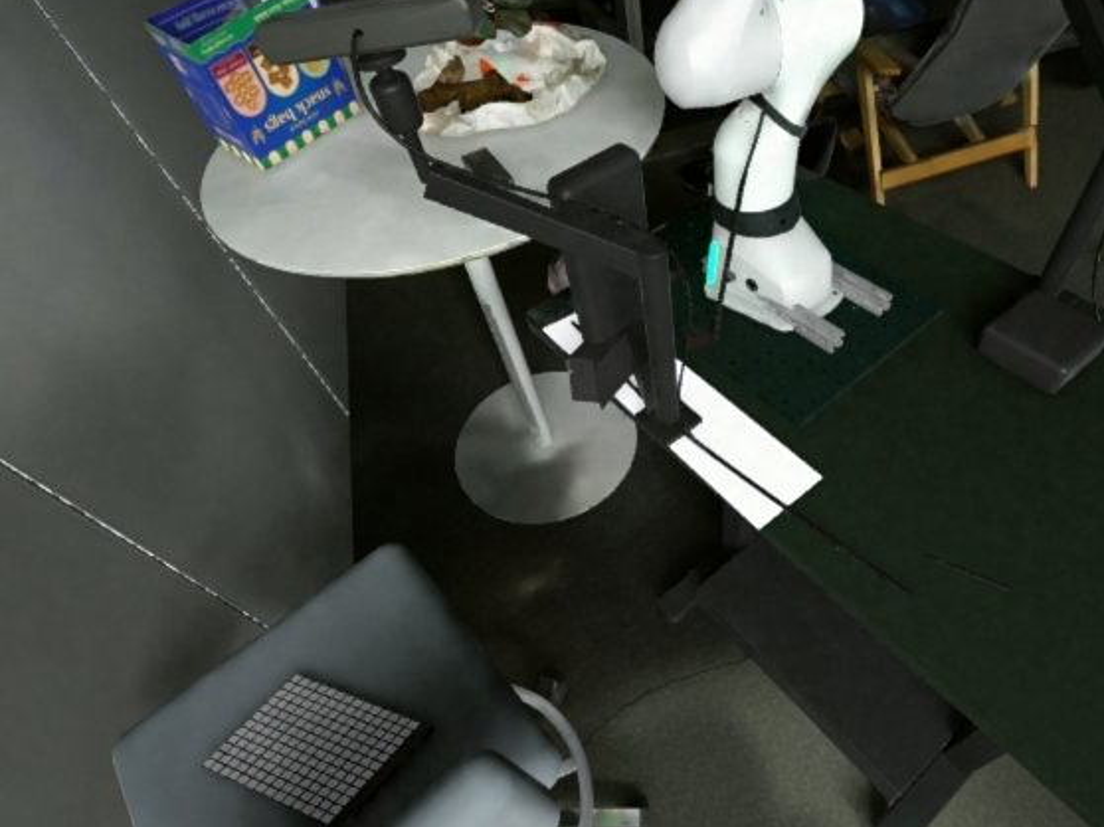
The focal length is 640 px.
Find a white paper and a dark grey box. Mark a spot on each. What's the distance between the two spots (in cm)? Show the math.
White paper: at (776, 463), depth ≈ 81.8 cm
Dark grey box: at (1023, 335), depth ≈ 83.4 cm
Offset across the image ≈ 36.4 cm
Depth offset = 83.4 - 81.8 = 1.6 cm
Straight-line distance = √(offset across the image² + depth offset²) = √(36.4² + 1.6²) = 36.4 cm
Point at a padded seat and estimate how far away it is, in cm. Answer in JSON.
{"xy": [177, 808], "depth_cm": 78.3}
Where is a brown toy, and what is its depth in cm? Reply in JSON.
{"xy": [487, 93], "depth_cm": 121.9}
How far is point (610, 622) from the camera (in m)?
1.76
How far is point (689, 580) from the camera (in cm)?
167.6
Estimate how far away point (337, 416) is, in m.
2.20
